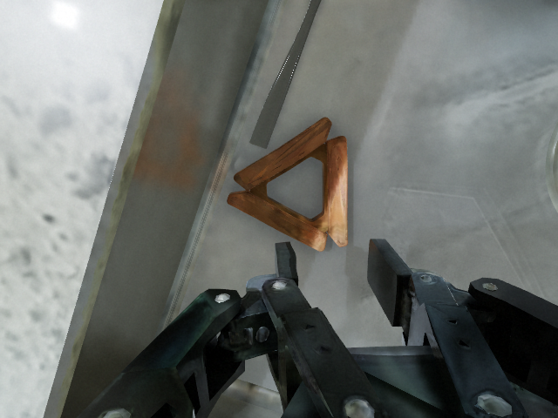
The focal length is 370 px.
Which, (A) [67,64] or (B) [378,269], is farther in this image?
(B) [378,269]

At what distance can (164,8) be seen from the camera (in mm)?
95

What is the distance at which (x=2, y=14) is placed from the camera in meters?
0.093

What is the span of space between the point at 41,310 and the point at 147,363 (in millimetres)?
42

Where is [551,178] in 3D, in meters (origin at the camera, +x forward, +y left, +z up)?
(0.262, -0.191, 0.022)

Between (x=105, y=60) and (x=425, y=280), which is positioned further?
(x=425, y=280)

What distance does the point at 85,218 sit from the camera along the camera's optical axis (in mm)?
103

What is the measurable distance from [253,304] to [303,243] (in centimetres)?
13.4

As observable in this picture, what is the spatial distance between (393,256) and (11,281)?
0.426 feet

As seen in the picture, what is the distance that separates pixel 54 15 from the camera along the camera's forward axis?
93 millimetres

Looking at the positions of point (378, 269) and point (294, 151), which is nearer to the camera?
point (378, 269)

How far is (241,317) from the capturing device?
0.115 meters

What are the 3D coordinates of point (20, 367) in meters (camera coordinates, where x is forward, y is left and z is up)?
(0.112, 0.077, -0.047)

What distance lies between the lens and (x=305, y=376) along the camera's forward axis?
0.082 meters

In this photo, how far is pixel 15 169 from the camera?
100 millimetres

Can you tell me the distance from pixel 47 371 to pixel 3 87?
0.268 ft

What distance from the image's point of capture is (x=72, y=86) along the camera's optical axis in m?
0.096

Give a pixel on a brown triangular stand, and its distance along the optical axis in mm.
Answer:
[333,207], 249 mm
